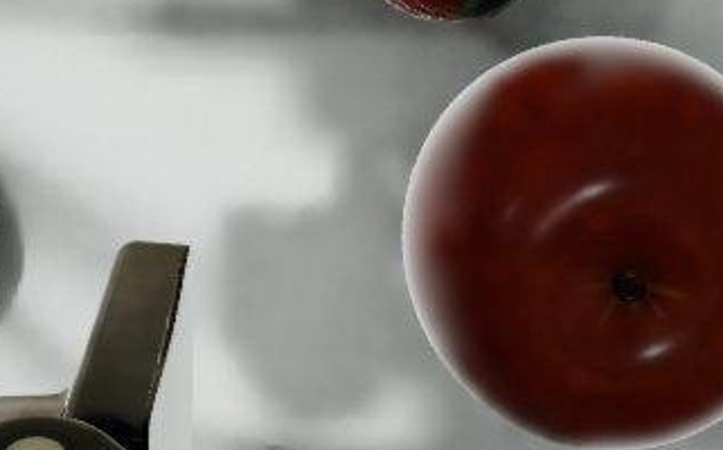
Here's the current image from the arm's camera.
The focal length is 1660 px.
I'd like to know the distance between the red apple at pixel (681, 221) and the spot at pixel (712, 322). (Unit: cm) Digits only. -> 1.9
Depth to the spot at pixel (591, 167), please. (Unit: cm) Digits only. -> 27.2
Estimate how far from the lens the red apple at pixel (681, 221) is. (Unit: cm) Digits only. -> 27.2
Guess how far the spot at pixel (176, 286) is from the lens. (Unit: cm) Digits only. -> 14.5
Judging from the image, how far is the spot at pixel (620, 246) from the spot at pixel (176, 286)? (Unit: cm) Digits only. -> 14.3
